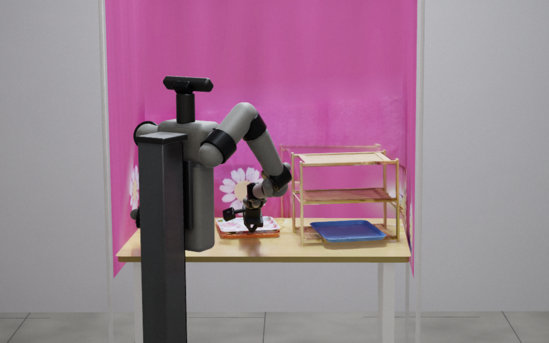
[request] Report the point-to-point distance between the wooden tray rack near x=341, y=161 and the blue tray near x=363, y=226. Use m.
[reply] 0.30
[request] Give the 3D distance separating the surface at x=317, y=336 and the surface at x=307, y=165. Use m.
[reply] 1.63
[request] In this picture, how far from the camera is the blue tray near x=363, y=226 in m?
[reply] 4.51
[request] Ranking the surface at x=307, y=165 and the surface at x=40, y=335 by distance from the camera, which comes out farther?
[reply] surface at x=40, y=335
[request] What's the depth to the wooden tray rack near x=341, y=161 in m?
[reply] 4.36
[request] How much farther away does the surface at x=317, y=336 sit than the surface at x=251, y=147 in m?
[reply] 1.85
